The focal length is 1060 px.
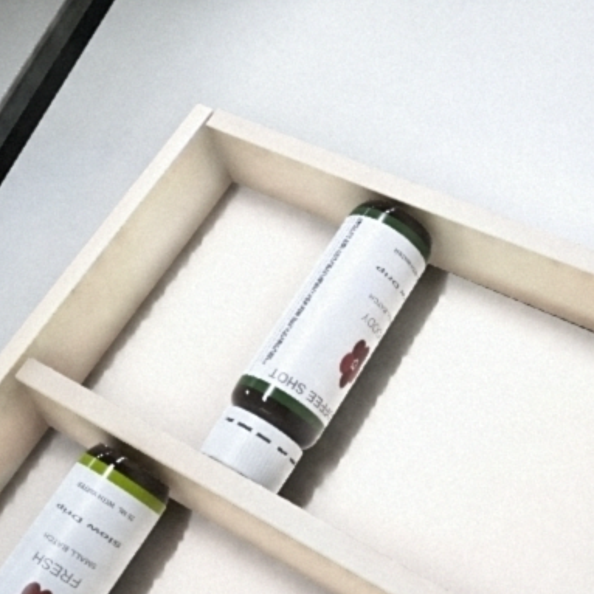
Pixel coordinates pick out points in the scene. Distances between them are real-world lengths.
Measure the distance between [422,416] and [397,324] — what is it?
0.090 feet

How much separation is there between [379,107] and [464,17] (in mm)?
41

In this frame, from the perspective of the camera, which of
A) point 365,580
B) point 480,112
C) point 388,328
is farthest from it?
point 480,112

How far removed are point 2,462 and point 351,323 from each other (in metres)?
0.10

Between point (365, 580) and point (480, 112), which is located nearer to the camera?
point (365, 580)

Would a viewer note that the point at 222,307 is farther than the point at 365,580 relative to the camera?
Yes

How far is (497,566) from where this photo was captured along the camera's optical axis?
23.7 cm

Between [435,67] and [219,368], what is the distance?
0.371 feet

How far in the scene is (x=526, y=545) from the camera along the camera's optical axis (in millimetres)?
238

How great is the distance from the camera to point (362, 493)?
256 mm

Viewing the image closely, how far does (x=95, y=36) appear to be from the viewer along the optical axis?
36.8 cm

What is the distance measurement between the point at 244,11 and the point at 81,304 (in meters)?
0.12

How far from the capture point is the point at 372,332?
0.26m

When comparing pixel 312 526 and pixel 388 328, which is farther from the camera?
pixel 388 328

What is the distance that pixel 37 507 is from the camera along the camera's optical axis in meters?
0.28

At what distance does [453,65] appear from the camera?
1.038 ft

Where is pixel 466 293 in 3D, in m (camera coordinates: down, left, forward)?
(-0.001, -0.044, 0.275)

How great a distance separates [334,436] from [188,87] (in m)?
0.14

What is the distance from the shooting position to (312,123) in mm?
321

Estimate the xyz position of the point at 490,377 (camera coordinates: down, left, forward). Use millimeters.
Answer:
(20, -48, 261)

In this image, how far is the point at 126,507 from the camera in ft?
0.82

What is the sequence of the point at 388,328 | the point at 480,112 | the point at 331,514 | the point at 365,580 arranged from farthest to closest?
1. the point at 480,112
2. the point at 388,328
3. the point at 331,514
4. the point at 365,580

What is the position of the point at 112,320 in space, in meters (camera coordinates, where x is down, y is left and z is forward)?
(0.007, 0.051, 0.296)
